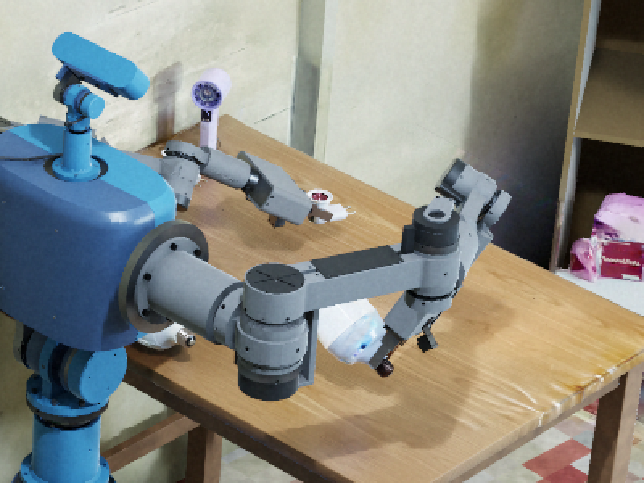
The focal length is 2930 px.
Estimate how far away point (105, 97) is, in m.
4.976
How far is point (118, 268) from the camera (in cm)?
407.2
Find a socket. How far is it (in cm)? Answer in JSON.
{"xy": [322, 200], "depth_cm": 478.2}
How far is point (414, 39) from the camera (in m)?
5.590
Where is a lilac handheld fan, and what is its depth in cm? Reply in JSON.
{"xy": [202, 89], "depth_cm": 500.4}
